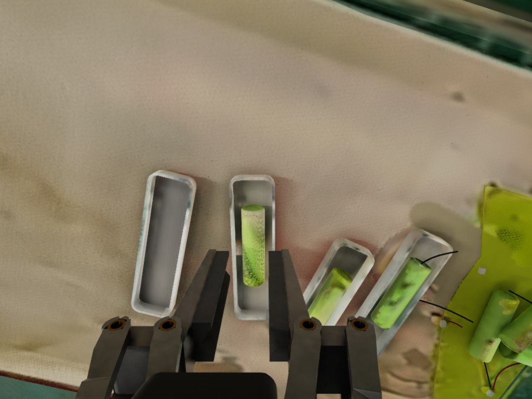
<question>Aligning with the green battery near x=257, y=239. Lateral correction? Vertical correction? Give it in m.</question>
<answer>Right by 0.005 m and up by 0.011 m.</answer>
<question>Is the target, the surface at x=117, y=231, left or right of where the fingers are?</question>
<answer>Left.</answer>
<question>Side of the surface at x=266, y=162 with respect to the end effector: left or right?</question>
<answer>Right.</answer>
<question>vertical distance from gripper axis to the surface at x=266, y=162 (end-effector frame)? Give it in m.</question>
<answer>Up by 0.056 m.</answer>
<question>gripper pushed 0.059 m where it points... still short of the surface at x=266, y=162? Answer yes or no.</question>
<answer>No.</answer>
<question>Is the gap between the fingertips and the surface at x=51, y=257 smaller than 0.06 m? Answer yes or no.</question>
<answer>No.</answer>
<question>up or down, gripper frame, gripper line to the surface at x=117, y=231, how far
Give it in m.</question>
<answer>Up by 0.007 m.</answer>
<question>Looking down the gripper's axis, how far ahead of the tips is the green battery near x=257, y=239? Give it in m.</question>
<answer>0.014 m.</answer>
